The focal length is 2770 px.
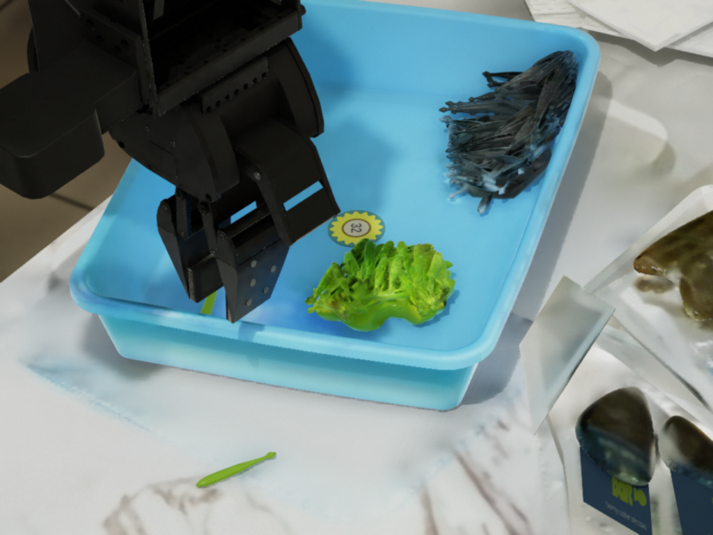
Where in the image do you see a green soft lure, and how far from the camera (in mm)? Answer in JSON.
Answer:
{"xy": [216, 475], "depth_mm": 1418}

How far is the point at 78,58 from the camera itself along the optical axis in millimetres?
1269

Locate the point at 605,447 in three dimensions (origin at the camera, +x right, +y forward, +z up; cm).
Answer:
(12.5, 139.5, -9.1)

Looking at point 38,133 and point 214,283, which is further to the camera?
point 214,283

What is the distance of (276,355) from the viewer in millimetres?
1446

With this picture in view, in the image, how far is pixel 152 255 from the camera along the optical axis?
154.3 cm

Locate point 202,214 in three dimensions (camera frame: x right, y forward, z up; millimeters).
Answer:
(-75, 1352, 26)

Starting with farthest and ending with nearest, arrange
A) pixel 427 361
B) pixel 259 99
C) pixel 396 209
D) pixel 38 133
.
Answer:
pixel 396 209
pixel 427 361
pixel 259 99
pixel 38 133

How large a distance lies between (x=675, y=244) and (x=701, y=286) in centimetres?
3.3

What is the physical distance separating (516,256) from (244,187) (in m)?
0.174

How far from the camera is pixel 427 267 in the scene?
1509 millimetres

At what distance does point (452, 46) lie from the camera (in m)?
1.640

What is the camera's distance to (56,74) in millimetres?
1262

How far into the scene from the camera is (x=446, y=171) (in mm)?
1604

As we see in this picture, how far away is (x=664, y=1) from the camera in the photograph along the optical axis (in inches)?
66.46

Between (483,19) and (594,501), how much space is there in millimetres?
369

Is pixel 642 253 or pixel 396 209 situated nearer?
pixel 642 253

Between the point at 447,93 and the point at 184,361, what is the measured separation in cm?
27.3
